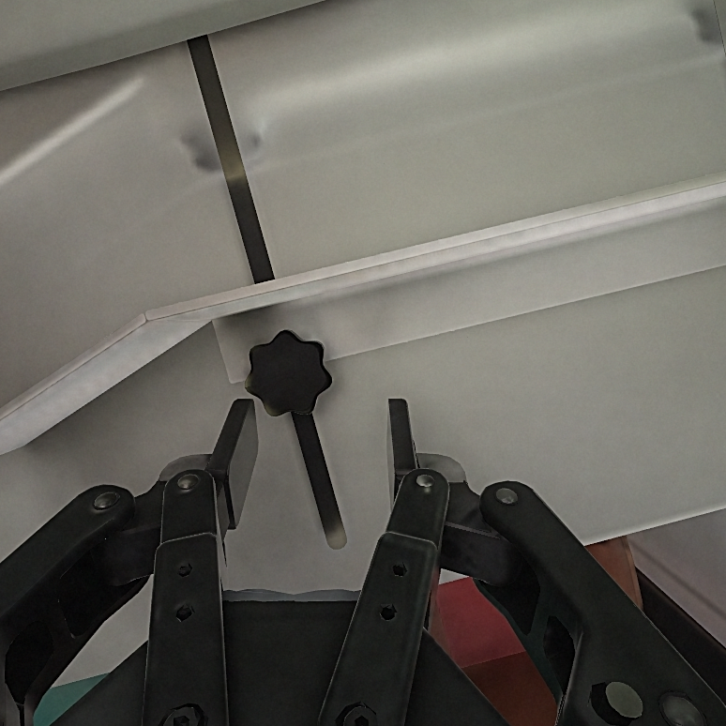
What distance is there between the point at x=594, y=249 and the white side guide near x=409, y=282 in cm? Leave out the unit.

7.3

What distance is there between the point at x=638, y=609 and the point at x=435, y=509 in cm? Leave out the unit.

4.1

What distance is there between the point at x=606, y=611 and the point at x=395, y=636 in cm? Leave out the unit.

3.9

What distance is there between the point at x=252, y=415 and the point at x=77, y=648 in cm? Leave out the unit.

7.3

